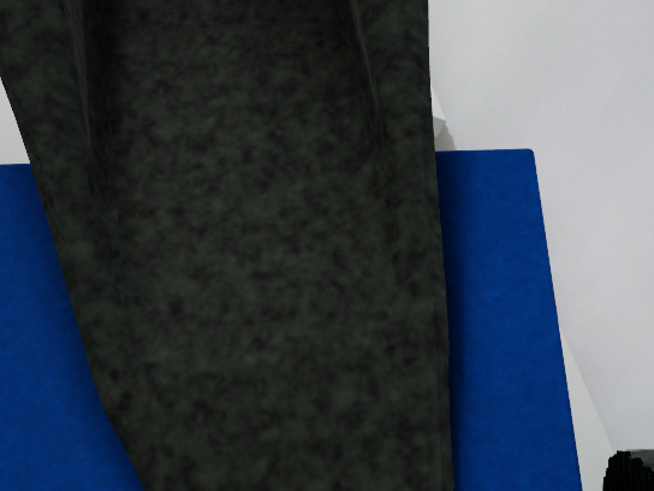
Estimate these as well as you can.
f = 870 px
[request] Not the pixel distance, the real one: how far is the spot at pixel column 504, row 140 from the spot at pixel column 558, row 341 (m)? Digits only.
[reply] 0.706
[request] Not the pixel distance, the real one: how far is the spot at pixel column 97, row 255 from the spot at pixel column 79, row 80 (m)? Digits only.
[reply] 0.015
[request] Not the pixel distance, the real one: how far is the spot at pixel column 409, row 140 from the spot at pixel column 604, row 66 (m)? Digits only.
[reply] 0.628
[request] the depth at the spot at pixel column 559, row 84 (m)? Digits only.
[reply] 0.697
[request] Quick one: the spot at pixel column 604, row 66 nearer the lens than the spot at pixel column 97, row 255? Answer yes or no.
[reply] no
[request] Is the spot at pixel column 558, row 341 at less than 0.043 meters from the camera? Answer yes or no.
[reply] no
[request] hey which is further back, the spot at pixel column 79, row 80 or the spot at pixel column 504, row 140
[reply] spot at pixel column 504, row 140
